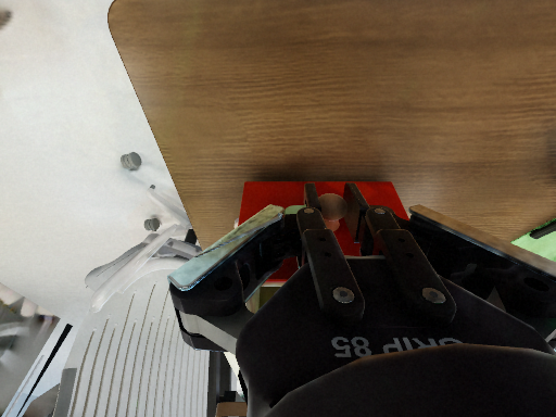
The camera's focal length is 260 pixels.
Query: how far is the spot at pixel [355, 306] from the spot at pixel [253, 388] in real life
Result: 3.2 centimeters.
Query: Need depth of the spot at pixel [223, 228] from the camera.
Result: 25.9 centimeters.
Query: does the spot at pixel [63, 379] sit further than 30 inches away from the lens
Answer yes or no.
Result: No.
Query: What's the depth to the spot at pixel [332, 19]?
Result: 13.6 centimeters.
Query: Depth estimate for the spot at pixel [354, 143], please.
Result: 18.9 centimeters.
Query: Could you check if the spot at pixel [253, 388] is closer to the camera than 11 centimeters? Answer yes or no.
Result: Yes.
